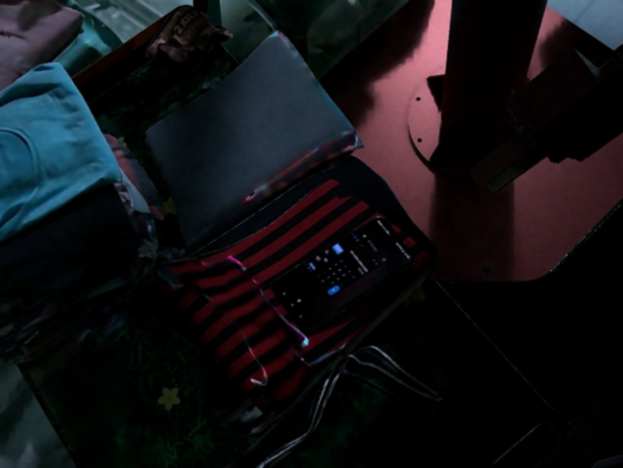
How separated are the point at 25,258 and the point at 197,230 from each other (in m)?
0.213

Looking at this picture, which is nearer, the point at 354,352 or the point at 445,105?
the point at 354,352

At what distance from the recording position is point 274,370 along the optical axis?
78.0 cm

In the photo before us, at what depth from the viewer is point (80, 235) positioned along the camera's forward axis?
80.6 centimetres

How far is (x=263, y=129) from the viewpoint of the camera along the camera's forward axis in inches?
37.62

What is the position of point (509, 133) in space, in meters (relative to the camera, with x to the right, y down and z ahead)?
(0.345, -0.176, 1.236)

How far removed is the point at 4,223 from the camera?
0.809 meters

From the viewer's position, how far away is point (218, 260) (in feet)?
2.794

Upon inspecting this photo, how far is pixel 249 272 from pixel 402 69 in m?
0.673

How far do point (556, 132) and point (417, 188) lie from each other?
2.017 ft

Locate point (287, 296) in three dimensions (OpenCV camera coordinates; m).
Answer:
(-0.028, 0.074, 0.832)

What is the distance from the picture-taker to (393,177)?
4.190 feet

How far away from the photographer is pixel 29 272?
0.796 meters

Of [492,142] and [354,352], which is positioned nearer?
[354,352]

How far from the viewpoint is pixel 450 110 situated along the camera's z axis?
3.967ft

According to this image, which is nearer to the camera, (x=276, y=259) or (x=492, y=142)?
(x=276, y=259)

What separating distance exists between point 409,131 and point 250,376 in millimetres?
677
